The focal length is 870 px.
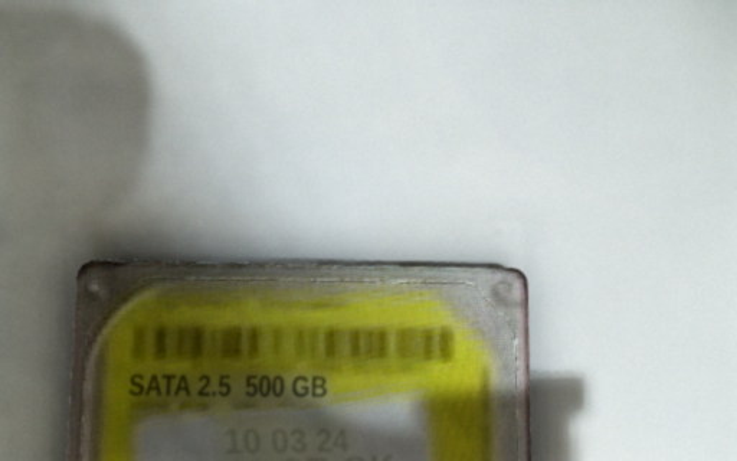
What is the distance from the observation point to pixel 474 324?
13.5 centimetres

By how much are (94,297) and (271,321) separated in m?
0.027

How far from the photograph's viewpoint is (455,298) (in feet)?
0.445

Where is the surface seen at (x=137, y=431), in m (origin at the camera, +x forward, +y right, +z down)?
(0.129, -0.034, 0.030)

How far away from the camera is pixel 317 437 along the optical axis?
0.131m

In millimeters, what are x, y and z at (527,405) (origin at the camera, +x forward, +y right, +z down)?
(134, 25, 27)

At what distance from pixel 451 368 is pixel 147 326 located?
0.153 ft

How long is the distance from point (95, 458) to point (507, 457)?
6.1cm

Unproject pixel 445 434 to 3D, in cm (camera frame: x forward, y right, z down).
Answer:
(13.2, 1.2, 3.1)

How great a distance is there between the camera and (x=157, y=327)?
13.2 cm

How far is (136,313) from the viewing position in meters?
0.132

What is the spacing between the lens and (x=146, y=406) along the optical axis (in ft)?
0.426

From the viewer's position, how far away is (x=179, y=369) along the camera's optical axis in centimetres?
13.1

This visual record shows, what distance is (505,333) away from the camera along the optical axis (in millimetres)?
135

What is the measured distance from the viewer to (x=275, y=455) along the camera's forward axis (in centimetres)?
13.0

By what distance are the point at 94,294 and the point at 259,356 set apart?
27mm
